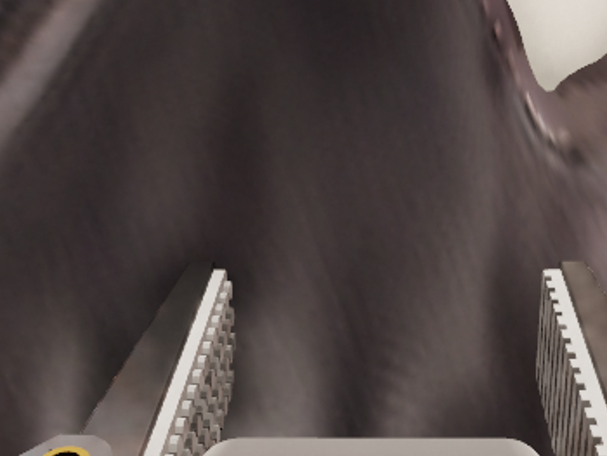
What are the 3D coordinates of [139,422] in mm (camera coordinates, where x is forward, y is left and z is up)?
(131, 21, -25)

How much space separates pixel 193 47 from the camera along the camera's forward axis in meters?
0.18

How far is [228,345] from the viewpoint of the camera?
0.566 ft

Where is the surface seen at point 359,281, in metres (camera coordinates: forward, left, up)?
(0.181, -0.010, -0.010)

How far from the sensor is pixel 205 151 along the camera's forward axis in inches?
7.26

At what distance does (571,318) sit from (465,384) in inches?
1.42

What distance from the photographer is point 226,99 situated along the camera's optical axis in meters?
0.18

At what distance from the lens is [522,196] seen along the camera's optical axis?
19.8 cm

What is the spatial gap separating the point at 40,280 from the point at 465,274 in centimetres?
7.7

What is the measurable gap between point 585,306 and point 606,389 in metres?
0.02

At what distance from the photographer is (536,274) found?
191mm

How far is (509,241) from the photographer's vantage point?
19.2 centimetres

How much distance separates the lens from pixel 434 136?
193mm

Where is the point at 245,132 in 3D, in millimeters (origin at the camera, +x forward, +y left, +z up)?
(185, 11, 18)

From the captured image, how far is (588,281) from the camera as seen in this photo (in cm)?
16.1

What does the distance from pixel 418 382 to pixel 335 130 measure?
4.9 cm
